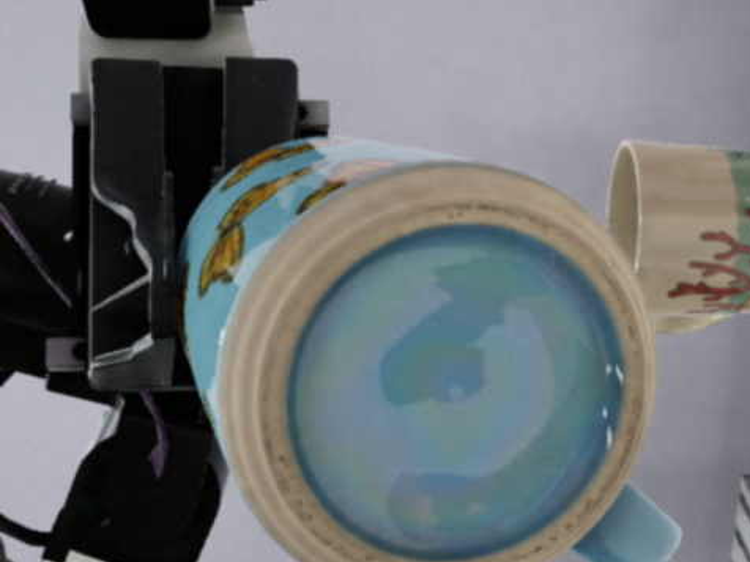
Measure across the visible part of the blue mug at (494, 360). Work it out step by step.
Real size ≈ 8.7 cm
Opposite edges: (195, 382), (656, 349)
Size in pixels = √((656 - 195)² + (382 - 349)²) = 462 px
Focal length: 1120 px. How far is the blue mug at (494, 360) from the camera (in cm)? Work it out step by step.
Distance = focal length · real size / size in pixels = 1120 · 8.7 / 462 = 21.1 cm
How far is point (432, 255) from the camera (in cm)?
20.1
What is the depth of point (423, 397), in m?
0.206
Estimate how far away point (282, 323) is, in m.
0.191
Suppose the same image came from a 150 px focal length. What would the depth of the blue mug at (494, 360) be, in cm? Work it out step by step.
Distance = focal length · real size / size in pixels = 150 · 8.7 / 462 = 2.8 cm
